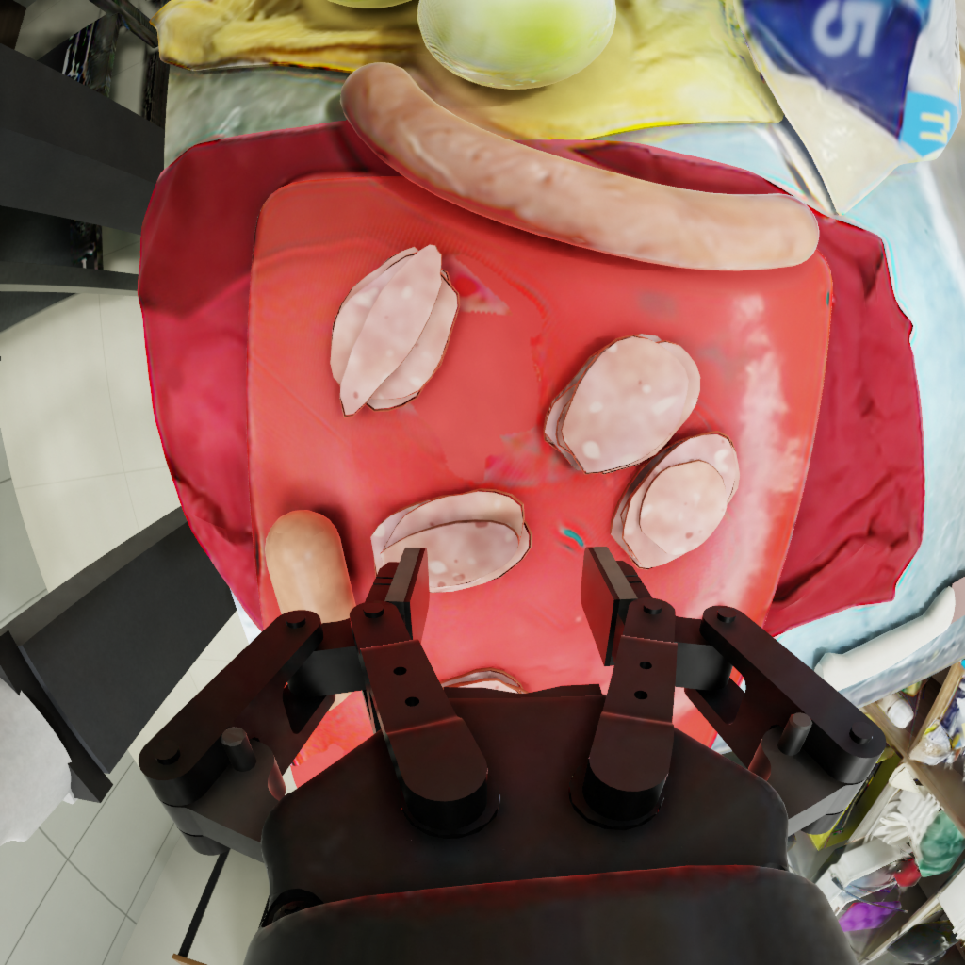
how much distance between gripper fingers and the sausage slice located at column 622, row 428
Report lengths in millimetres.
Approximately 74 mm.
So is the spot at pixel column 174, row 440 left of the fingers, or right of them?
Left.
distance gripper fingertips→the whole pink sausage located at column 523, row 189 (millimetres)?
Approximately 129 mm.
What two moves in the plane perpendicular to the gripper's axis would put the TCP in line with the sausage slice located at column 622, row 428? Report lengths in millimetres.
46 mm to the right, 42 mm up.
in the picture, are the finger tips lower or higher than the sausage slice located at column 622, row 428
Lower.
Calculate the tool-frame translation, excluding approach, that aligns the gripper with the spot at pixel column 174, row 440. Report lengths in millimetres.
157 mm to the left, 35 mm up.
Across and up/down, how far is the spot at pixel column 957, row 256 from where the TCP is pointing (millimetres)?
287 mm to the right, 158 mm up.
